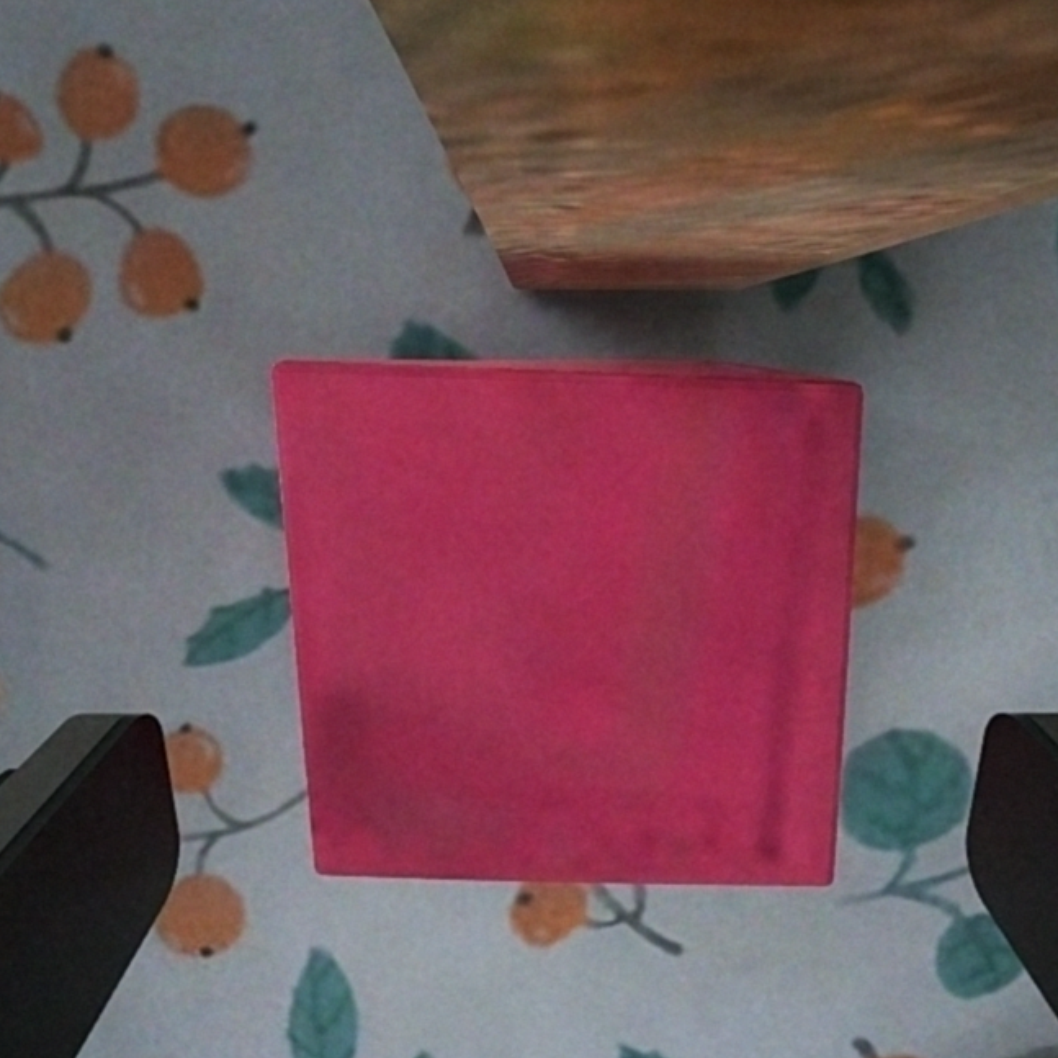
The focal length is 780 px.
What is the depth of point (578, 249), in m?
0.100
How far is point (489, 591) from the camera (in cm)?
10.2
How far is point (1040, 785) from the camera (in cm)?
7.1
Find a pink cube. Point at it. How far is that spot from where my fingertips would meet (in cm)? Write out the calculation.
Where the fingertips would meet: at (571, 750), depth ~ 8.8 cm
Pink cube: at (687, 600), depth ~ 10.2 cm
Forward = object depth - fingertip depth = 10.2 - 8.8 = 1.4 cm
Right of the fingertips ~ 1.6 cm
Down from the fingertips ~ -1.4 cm
Straight-line distance = sqrt(forward**2 + right**2 + down**2) = sqrt(1.4**2 + 1.6**2 + (-1.4)**2) = 2.5 cm
